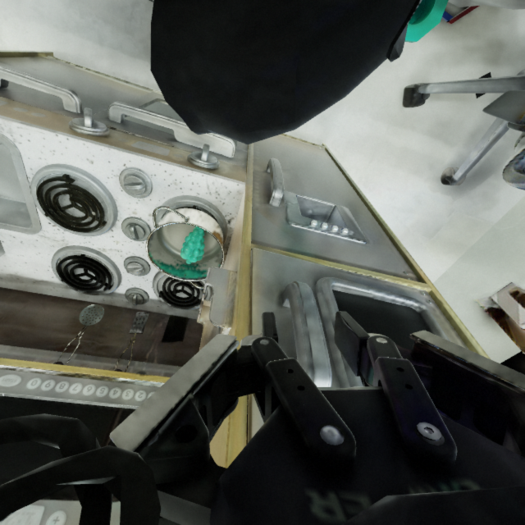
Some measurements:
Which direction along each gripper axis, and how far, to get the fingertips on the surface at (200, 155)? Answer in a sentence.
The gripper should go 126 millimetres to the left, 169 millimetres up and 342 millimetres forward.
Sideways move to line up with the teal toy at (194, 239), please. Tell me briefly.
About 137 millimetres to the left, I think.
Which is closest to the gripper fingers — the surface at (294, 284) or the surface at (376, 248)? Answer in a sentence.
It's the surface at (294, 284) that's closer.
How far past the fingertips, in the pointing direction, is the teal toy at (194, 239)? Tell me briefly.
Approx. 302 millimetres.
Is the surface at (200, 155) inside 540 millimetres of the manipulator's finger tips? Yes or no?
yes
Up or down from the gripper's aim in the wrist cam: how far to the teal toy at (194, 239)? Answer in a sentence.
Nudge it 23 millimetres up.
